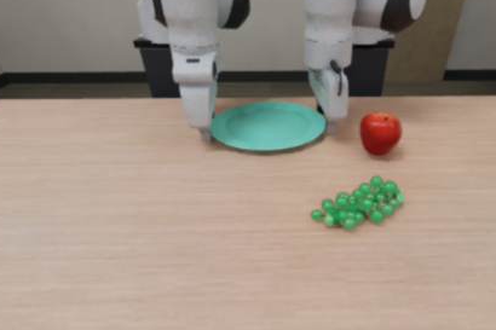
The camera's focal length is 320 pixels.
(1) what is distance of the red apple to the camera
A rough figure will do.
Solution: 0.55 m
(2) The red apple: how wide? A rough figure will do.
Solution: 0.07 m
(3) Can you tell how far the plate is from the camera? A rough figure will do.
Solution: 0.70 m
